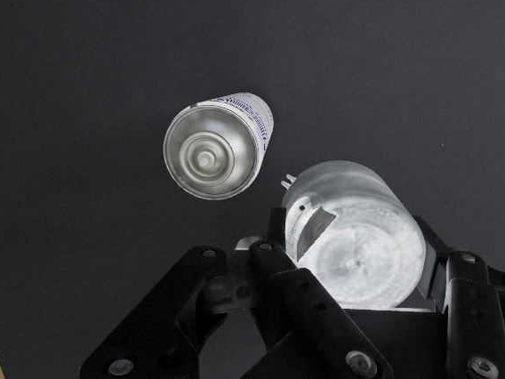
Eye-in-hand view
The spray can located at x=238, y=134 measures 5.8 centimetres across.
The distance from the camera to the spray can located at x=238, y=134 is 19.7 centimetres.
